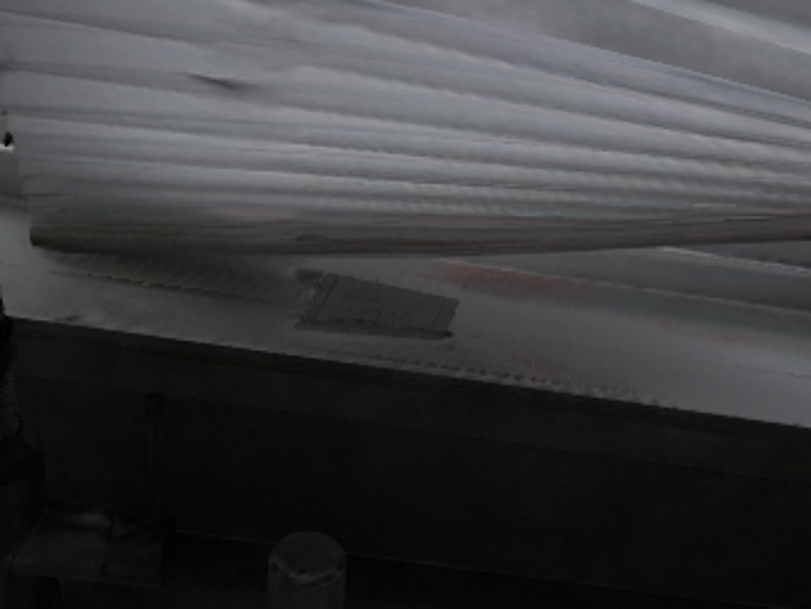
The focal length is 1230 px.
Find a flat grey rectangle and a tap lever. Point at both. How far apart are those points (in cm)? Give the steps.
Flat grey rectangle: at (369, 314), depth ≈ 67.4 cm
Tap lever: at (130, 533), depth ≈ 65.0 cm
Gap across the image ≈ 17.0 cm
Depth gap = 67.4 - 65.0 = 2.4 cm
Total distance = √(gap across the image² + depth gap²) = √(17.0² + 2.4²) = 17.2 cm
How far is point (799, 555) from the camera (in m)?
0.750
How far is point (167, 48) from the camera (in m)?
0.598
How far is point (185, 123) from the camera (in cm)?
62.7
